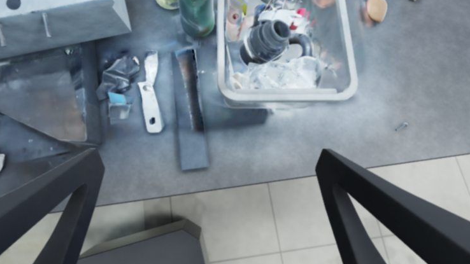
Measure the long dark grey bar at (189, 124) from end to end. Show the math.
Physical span ≈ 22.7 cm
Opposite edges: (181, 50), (194, 168)
Span in pixels = √((194 − 181)² + (168 − 50)²) = 119 px
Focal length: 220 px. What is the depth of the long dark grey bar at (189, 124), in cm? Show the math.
Distance = focal length × physical span / span in pixels = 220 × 22.7 / 119 = 42.0 cm
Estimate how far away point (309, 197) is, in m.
1.230
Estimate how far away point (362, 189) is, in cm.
7.3
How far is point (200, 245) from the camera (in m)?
0.957
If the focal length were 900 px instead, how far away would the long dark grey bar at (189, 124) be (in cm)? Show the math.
Distance = focal length × physical span / span in pixels = 900 × 22.7 / 119 = 171.7 cm
